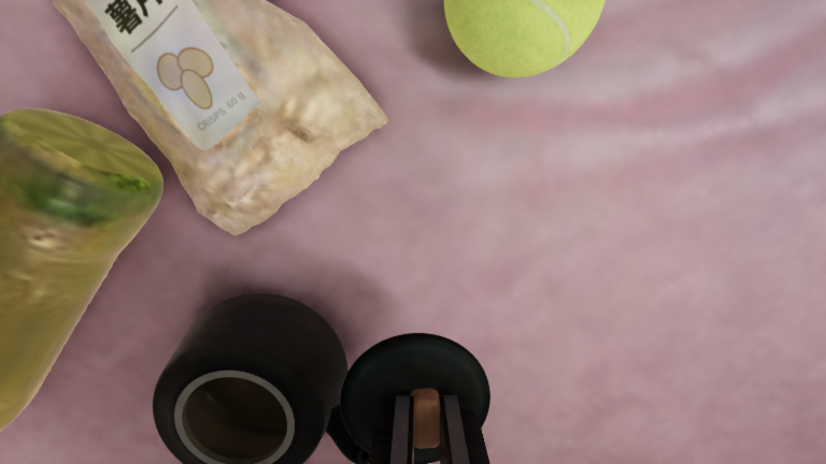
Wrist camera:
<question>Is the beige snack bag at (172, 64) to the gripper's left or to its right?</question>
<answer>left</answer>
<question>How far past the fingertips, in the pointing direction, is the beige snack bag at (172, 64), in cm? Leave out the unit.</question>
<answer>7.0</answer>
